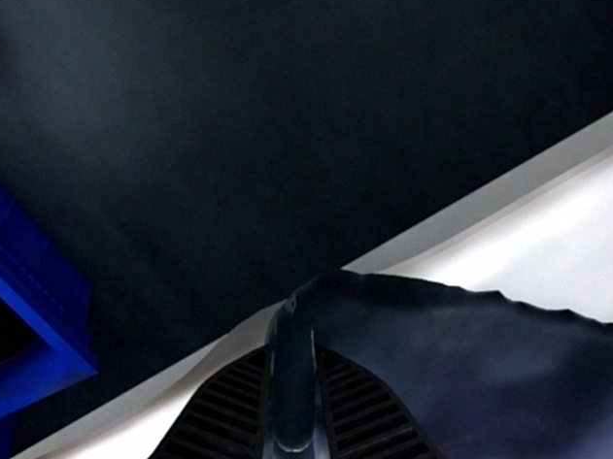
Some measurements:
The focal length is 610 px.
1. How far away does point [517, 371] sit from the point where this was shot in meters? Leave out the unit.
0.159
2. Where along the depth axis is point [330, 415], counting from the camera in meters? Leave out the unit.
0.120
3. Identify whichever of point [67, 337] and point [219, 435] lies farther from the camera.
point [67, 337]
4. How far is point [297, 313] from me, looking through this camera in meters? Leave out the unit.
0.136
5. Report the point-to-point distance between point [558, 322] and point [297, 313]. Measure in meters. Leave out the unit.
0.064
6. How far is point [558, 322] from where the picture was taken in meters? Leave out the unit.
0.150
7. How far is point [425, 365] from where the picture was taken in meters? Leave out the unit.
0.148
